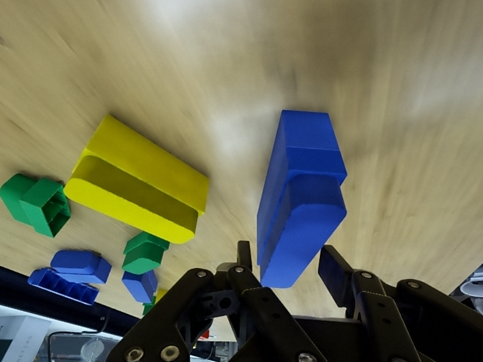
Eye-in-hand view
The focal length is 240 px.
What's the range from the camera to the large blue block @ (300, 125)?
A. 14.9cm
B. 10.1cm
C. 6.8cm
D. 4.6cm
A
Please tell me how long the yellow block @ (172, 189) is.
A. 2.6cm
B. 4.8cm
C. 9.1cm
C
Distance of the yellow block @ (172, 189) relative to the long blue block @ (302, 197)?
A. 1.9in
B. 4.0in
B
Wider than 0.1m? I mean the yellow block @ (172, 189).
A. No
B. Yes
A
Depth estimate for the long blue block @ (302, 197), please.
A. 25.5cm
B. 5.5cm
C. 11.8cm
C
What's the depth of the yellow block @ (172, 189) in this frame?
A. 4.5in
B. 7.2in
B
